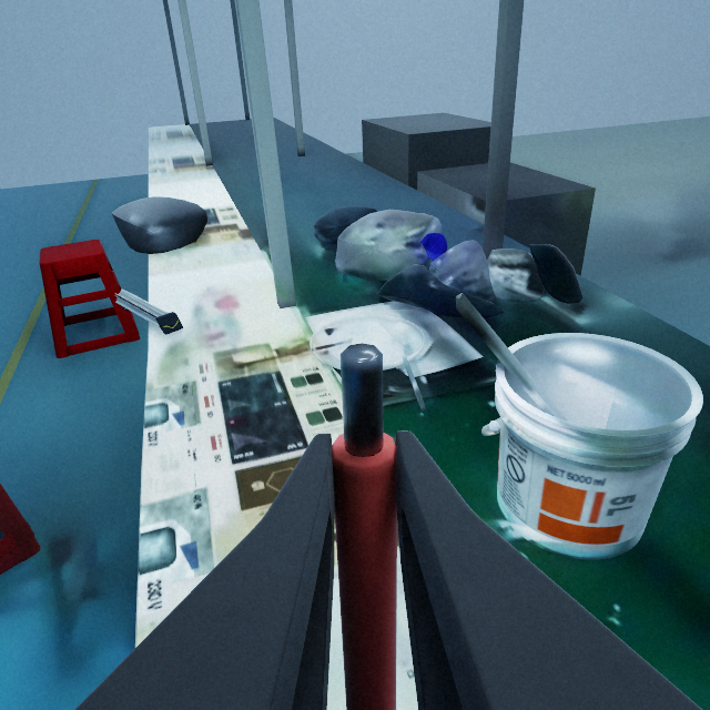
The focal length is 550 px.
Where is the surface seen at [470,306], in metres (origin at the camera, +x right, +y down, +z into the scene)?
(0.131, -0.055, 0.622)

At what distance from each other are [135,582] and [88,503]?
0.419 meters

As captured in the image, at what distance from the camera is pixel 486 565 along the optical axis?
0.211 feet

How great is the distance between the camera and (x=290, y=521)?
0.247ft

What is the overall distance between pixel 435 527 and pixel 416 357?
1010 mm

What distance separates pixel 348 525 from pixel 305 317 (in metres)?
1.167

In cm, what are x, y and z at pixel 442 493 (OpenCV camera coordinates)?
(1.3, 2.1, 8.2)

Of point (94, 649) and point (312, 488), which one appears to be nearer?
point (312, 488)

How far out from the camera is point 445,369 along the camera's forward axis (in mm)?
1040

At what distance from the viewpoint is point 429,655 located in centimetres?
8.9

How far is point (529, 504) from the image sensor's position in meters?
0.651

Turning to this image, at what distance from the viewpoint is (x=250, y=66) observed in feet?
3.496

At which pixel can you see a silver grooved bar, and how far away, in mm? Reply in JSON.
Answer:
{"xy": [160, 318], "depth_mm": 1200}

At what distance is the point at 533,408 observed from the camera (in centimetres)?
58.4

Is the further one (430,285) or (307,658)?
(430,285)

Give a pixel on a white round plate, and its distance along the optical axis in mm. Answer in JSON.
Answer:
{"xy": [356, 326], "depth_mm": 1211}

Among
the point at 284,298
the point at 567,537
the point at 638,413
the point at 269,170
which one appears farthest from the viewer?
the point at 284,298

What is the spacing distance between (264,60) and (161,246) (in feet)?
2.638

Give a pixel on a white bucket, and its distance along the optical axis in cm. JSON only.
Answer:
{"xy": [611, 433], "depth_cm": 54.3}

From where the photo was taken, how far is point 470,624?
0.180 ft
